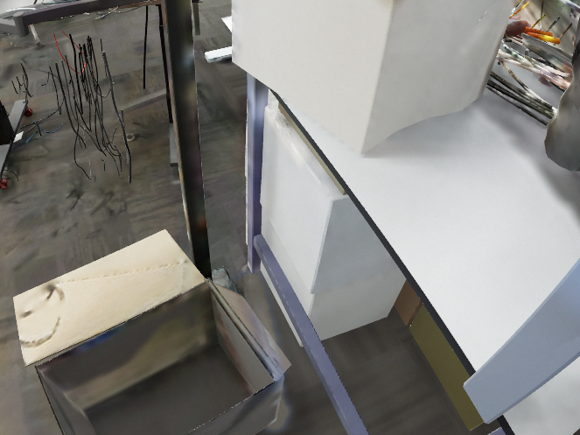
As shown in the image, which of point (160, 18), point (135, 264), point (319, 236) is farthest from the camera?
point (160, 18)

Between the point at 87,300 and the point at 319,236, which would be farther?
the point at 87,300

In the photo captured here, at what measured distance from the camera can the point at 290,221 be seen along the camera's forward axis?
1.081m

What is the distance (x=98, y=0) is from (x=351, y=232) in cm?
79.5

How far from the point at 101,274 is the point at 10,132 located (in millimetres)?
1167

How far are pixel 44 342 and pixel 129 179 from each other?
859 millimetres

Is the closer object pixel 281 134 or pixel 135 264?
pixel 281 134

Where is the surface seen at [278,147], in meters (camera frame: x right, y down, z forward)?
(-0.025, -0.156, 1.014)

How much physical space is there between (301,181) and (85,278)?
595 mm

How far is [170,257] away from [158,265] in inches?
1.45

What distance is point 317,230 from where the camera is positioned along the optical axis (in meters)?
0.946

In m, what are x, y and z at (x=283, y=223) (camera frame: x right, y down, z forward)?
(-0.015, 0.015, 1.133)

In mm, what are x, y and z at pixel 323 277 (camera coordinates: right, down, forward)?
(77, 139, 1055)

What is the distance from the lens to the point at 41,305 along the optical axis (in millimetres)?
994

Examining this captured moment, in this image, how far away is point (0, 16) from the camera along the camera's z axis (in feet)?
3.746

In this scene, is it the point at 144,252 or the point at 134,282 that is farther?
the point at 144,252

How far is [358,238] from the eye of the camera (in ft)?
3.228

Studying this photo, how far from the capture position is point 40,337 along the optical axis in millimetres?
928

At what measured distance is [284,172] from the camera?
40.31 inches

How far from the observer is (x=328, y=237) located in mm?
937

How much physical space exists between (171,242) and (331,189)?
0.505 meters

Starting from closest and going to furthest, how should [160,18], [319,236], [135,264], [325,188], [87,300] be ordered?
[325,188] < [319,236] < [87,300] < [135,264] < [160,18]

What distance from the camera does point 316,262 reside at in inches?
39.54
